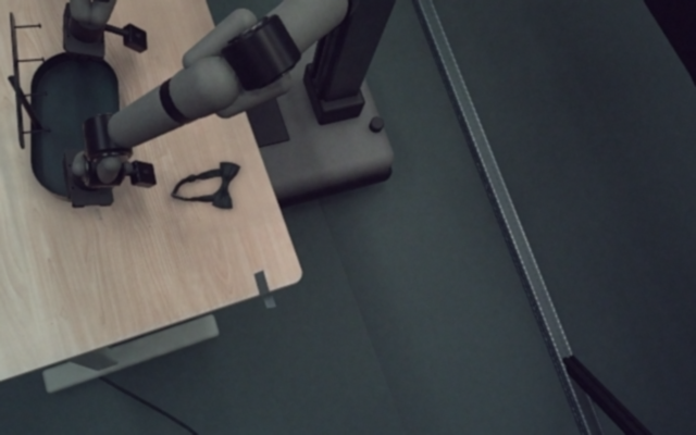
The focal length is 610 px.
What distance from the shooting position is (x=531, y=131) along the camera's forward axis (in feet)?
6.906

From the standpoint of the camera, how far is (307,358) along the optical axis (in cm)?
173.0

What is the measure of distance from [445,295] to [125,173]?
1.163 metres

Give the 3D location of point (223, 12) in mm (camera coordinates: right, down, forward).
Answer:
(-411, -676, 2020)

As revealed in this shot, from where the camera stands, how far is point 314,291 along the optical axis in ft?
5.880

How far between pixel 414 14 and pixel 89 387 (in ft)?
5.181

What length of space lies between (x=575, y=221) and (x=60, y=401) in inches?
64.15

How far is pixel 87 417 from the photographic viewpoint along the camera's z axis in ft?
5.188

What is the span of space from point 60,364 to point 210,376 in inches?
15.05

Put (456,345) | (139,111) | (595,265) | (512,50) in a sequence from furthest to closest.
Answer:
1. (512,50)
2. (595,265)
3. (456,345)
4. (139,111)

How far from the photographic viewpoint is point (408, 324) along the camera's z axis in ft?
5.957

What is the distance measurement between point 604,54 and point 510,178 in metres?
0.668

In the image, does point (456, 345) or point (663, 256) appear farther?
point (663, 256)

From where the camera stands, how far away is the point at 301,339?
5.718 ft

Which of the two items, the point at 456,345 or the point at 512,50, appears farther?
the point at 512,50

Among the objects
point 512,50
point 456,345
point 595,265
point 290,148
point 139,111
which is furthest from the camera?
point 512,50

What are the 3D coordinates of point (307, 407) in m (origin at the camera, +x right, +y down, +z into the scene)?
(-0.112, 0.523, 1.690)

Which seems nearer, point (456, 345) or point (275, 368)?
point (275, 368)

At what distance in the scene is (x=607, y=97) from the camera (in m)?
2.210

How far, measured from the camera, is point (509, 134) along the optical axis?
6.838 feet

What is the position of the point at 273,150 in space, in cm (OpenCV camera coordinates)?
(-20.5, -18.4, 168.3)

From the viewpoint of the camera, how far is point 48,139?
3.742 ft

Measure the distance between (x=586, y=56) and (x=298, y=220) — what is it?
1.255m
